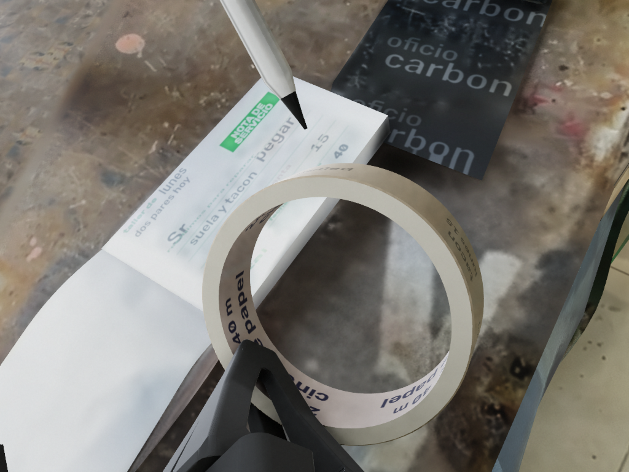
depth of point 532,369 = 34.0 centimeters
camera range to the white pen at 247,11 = 22.0 centimeters
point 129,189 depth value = 42.8 centimeters
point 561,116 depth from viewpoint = 41.8 centimeters
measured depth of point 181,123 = 45.1 centimeters
